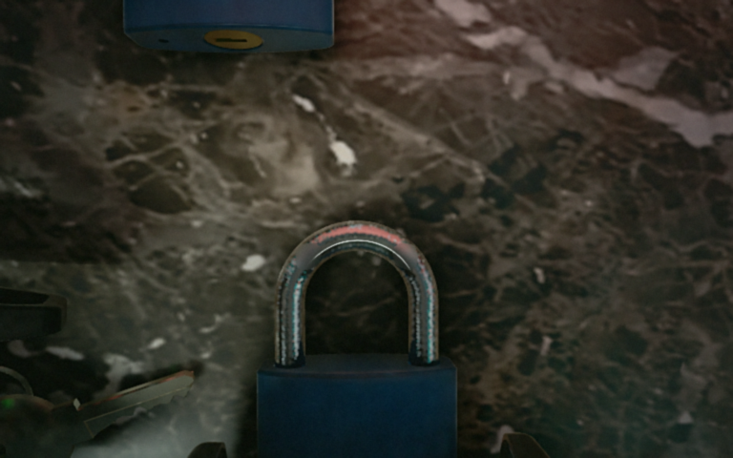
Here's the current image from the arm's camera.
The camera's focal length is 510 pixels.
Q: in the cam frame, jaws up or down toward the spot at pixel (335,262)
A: up
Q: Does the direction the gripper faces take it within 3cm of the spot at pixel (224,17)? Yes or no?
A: no
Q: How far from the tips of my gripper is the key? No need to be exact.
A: 6cm
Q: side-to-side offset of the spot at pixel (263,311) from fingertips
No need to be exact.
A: left: 2cm
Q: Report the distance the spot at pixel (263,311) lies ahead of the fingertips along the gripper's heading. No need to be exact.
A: 2cm
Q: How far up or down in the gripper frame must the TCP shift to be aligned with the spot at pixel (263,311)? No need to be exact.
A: up: 2cm
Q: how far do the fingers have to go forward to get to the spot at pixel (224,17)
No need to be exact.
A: 3cm
